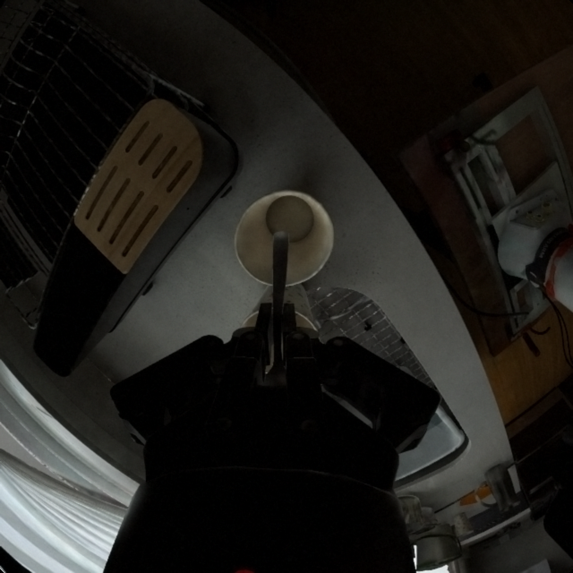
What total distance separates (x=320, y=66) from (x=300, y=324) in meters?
1.168

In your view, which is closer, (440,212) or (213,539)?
(213,539)

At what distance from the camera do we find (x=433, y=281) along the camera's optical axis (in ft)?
1.182

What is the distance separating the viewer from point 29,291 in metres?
0.421

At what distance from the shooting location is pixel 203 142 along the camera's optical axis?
142mm

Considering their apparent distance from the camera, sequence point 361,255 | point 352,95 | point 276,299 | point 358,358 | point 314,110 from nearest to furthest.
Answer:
point 358,358 < point 276,299 < point 314,110 < point 361,255 < point 352,95

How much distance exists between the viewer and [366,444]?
0.244ft

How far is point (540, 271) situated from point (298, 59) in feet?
3.932

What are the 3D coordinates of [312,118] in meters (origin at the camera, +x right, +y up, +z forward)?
(0.031, 0.199, 0.287)

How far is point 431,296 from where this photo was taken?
1.215ft

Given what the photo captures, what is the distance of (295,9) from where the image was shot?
2.662ft

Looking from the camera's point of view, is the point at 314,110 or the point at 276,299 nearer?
the point at 276,299

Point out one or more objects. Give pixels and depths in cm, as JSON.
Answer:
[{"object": "black container", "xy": [95, 292], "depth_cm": 25.0}, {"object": "metal sink grid", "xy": [367, 324], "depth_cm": 65.0}, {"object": "slotted wooden block", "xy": [111, 210], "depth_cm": 16.0}]

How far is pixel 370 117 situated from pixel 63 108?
1.150 metres

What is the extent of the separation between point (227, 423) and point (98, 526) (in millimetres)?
546

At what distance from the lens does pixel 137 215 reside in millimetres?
155

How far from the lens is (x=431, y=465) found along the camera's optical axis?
629 millimetres

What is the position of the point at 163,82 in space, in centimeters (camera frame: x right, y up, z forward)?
(-10.2, 16.9, 17.1)
